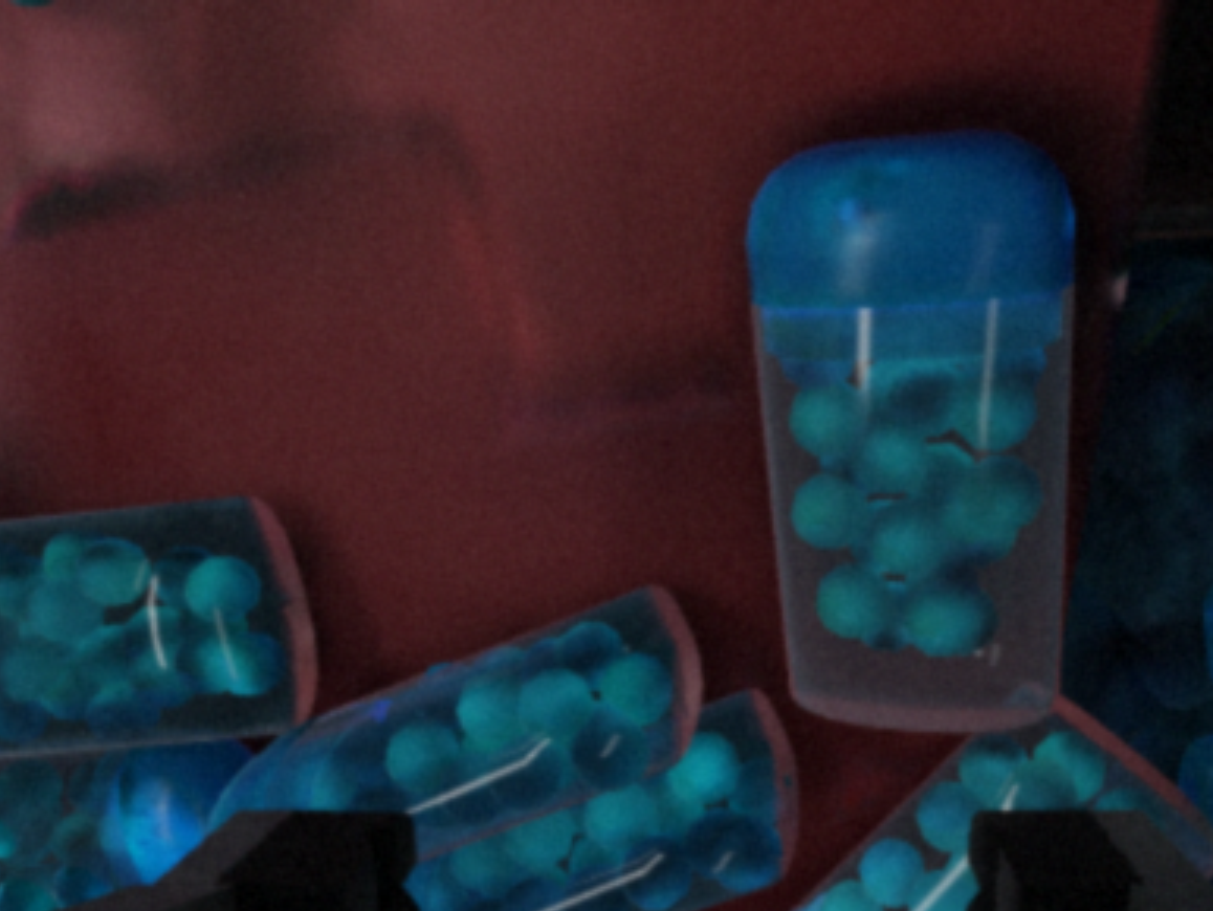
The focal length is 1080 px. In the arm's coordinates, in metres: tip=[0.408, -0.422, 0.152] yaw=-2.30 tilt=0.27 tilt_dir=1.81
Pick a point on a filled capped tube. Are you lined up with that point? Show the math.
Filled capped tube: at (890, 570)
Spot straight below the gripper: (773, 609)
Error right in the image ≈ 0.016 m
Error up in the image ≈ 0.016 m
Image right, in the arm's axes = (cos(yaw), sin(yaw)) = (cos(-2.30), sin(-2.30)) = (-0.666, -0.746)
Image up, in the arm's axes = (-sin(yaw), cos(yaw)) = (0.746, -0.666)
Move = error right × image right + error up × image up = 0.016 × (-0.666, -0.746) + 0.016 × (0.746, -0.666) = (0.001, -0.023) m
New position = tip + move = (0.408, -0.422) + (0.001, -0.023) = (0.409, -0.445) m
Distance to move = √(0.001² + (-0.023)²) = 0.023 m
Lined up (within 0.02 m)? 0.023 ≥ 0.02, so no
